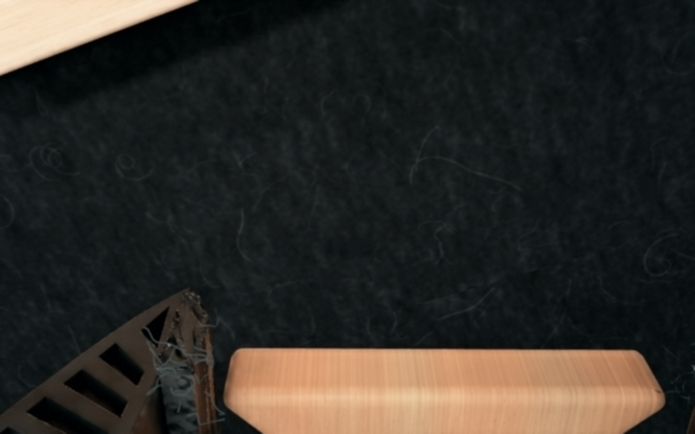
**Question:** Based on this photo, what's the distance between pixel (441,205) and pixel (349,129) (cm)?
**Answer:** 2.0cm

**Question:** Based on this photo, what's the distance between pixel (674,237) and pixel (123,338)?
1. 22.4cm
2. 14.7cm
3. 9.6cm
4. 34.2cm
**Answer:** 3

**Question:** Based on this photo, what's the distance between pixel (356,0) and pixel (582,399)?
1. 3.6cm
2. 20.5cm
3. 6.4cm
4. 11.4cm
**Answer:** 3

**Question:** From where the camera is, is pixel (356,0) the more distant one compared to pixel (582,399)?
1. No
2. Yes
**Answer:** 2

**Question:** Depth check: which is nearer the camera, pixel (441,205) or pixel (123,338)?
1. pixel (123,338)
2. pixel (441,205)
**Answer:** 1

